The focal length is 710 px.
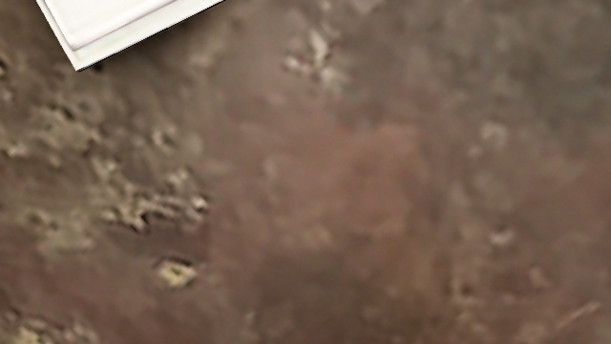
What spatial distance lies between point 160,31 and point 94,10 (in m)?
0.01

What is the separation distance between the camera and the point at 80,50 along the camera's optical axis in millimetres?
109

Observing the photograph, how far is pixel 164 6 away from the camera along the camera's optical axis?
0.11 metres

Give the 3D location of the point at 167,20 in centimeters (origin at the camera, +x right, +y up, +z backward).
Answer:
(-2.1, 2.3, -10.8)

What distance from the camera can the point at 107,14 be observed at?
0.347 ft

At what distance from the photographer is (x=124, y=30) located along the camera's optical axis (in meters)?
0.11

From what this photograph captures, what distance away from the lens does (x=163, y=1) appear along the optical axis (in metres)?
0.10

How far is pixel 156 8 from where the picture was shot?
10.6 centimetres

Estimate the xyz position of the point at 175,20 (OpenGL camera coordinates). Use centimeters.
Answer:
(-2.0, 2.3, -10.8)

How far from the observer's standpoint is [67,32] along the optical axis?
107 mm

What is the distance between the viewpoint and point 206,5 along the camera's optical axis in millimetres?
107

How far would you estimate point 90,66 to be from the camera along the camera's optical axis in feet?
0.37

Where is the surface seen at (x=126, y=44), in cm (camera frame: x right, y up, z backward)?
(-2.8, 2.0, -10.9)
